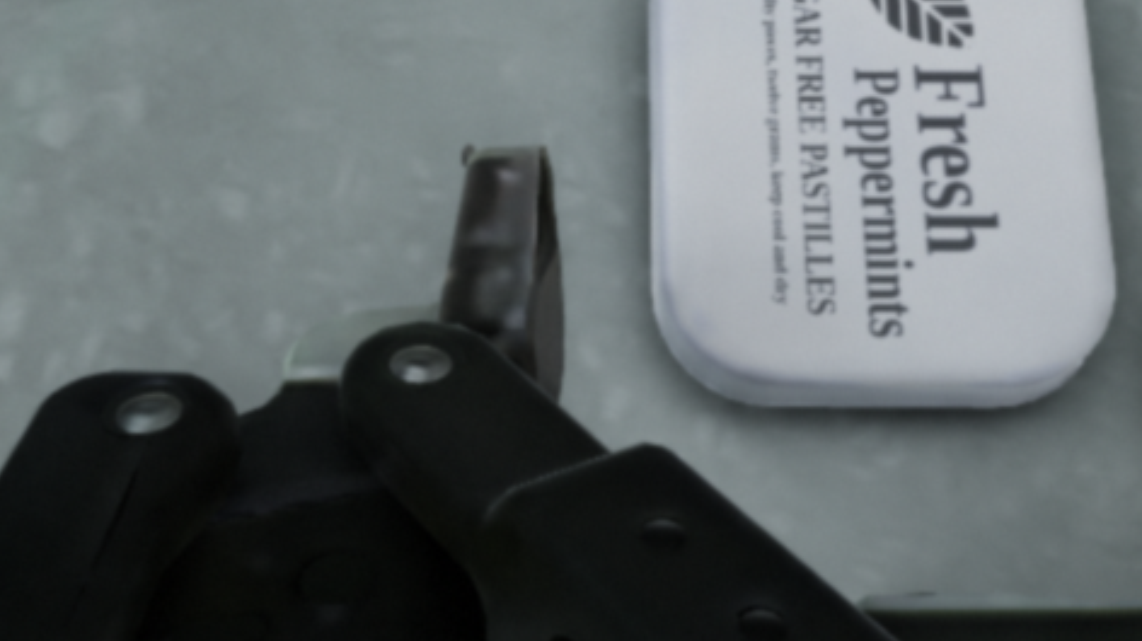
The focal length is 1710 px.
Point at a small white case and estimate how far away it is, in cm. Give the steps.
Location: (860, 257)
Edges: (650, 147), (1100, 147)
Span in the image = 1100 - 650 = 450 px
Real span ≈ 4.9 cm
Distance from the camera = focal length × real span / span in the image = 1710 × 4.9 / 450 = 18.6 cm
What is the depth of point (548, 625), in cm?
9.7
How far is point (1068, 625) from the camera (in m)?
0.099
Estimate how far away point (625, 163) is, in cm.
20.1
